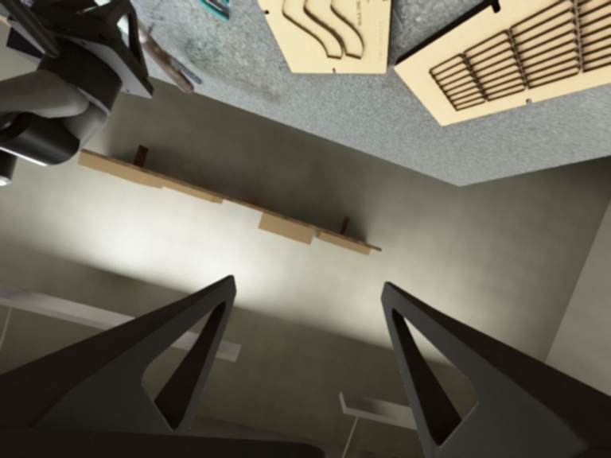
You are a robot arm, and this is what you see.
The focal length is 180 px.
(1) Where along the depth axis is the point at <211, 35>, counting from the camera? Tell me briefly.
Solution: Maybe 47.0 centimetres.
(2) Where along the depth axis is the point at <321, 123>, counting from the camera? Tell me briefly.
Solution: Maybe 70.4 centimetres.
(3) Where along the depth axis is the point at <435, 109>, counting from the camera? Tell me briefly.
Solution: Maybe 44.1 centimetres.
